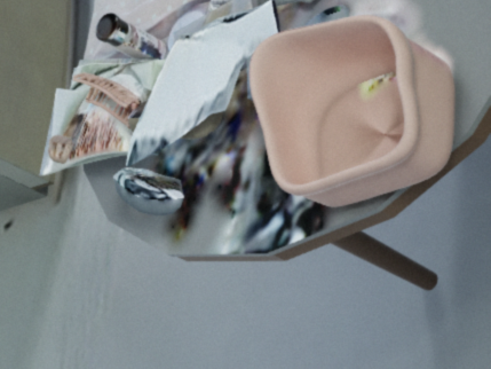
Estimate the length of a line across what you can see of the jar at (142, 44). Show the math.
Physical size: about 4.0 cm
Edges: (134, 58), (148, 34)
Size in pixels = sqrt((148 - 134)^2 + (58 - 34)^2) = 28 px
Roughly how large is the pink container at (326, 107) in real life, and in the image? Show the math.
Physical size: about 24.8 cm
Edges: (263, 130), (454, 82)
Size in pixels = sqrt((454 - 263)^2 + (130 - 82)^2) = 197 px
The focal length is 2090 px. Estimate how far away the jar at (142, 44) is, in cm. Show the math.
Depth = focal length * physical size / size in pixels = 2090 * 4.0 / 28 = 298.6 cm
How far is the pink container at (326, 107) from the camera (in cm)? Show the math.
Depth = focal length * physical size / size in pixels = 2090 * 24.8 / 197 = 263.1 cm
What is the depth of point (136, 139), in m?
2.86
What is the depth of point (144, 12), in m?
3.06
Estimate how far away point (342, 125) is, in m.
2.71
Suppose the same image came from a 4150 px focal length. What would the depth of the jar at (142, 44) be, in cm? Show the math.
Depth = focal length * physical size / size in pixels = 4150 * 4.0 / 28 = 592.9 cm
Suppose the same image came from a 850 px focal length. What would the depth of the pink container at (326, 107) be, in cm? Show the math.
Depth = focal length * physical size / size in pixels = 850 * 24.8 / 197 = 107.0 cm
